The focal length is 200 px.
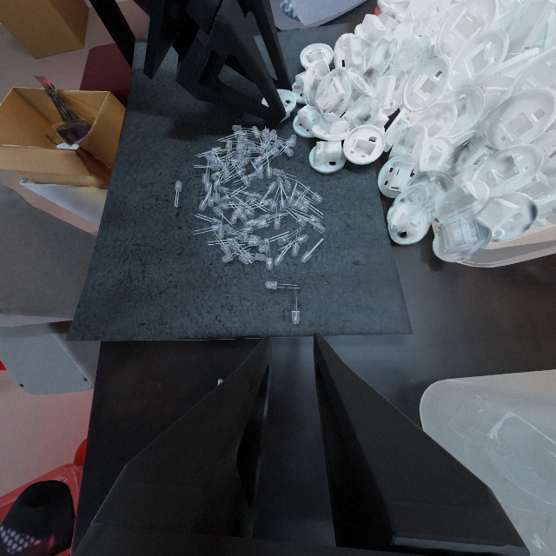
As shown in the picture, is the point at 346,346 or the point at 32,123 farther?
the point at 32,123

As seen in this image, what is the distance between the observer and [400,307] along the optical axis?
138mm

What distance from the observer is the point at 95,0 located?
14.67 inches

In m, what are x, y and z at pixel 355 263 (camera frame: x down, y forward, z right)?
(-0.011, 0.151, 0.060)

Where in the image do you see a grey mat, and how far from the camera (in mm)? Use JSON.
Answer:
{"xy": [174, 294], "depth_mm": 158}

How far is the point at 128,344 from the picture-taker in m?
0.161

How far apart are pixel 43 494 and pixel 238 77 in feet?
2.104

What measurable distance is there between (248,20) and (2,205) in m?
0.410

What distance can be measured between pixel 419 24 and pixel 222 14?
187 millimetres

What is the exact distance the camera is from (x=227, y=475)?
4.6cm

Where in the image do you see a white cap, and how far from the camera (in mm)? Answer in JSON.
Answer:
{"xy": [334, 81], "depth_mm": 162}

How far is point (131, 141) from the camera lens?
203 millimetres

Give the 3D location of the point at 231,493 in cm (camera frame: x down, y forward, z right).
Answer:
(5.3, 4.9, -1.1)

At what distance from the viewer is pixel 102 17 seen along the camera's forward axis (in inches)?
15.46

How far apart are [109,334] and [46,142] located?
856mm

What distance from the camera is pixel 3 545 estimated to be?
0.274 metres

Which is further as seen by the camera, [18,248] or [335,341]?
[18,248]

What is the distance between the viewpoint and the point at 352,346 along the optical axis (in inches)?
5.83

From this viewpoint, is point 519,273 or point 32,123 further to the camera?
point 32,123
